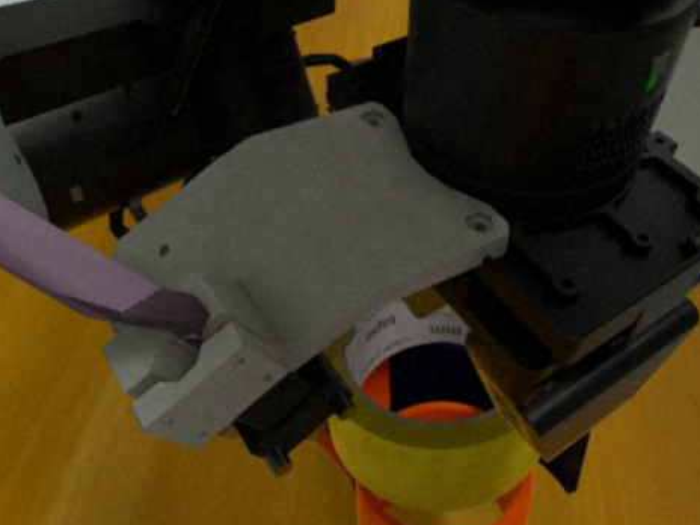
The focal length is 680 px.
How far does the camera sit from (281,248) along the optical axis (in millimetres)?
138

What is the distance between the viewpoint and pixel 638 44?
0.110 meters

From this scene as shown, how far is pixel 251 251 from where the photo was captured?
0.462 ft

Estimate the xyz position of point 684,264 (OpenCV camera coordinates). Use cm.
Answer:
(6.9, 0.1, 13.2)

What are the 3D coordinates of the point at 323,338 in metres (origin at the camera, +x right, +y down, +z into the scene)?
(-0.005, 0.014, 0.128)

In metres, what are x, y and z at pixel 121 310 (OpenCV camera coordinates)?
(-0.032, 0.007, 0.099)

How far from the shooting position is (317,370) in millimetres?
138

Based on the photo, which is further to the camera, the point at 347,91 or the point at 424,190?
the point at 347,91

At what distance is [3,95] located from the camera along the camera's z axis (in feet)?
0.690

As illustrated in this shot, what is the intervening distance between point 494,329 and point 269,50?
0.169m

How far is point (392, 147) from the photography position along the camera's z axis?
0.152 m

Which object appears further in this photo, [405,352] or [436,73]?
[405,352]

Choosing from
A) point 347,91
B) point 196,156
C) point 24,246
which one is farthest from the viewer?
point 196,156

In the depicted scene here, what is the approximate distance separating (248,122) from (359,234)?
0.152 m

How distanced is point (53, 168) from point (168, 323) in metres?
0.141

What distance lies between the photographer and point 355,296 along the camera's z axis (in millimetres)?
127

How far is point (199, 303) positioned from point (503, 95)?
0.064 meters

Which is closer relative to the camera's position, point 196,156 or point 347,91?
point 347,91

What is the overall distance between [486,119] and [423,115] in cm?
1.8

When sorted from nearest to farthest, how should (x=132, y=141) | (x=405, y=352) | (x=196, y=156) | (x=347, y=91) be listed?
(x=347, y=91)
(x=132, y=141)
(x=196, y=156)
(x=405, y=352)

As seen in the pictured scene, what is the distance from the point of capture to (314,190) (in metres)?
0.143

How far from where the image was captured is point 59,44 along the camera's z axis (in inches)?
8.43

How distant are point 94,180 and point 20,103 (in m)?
0.031
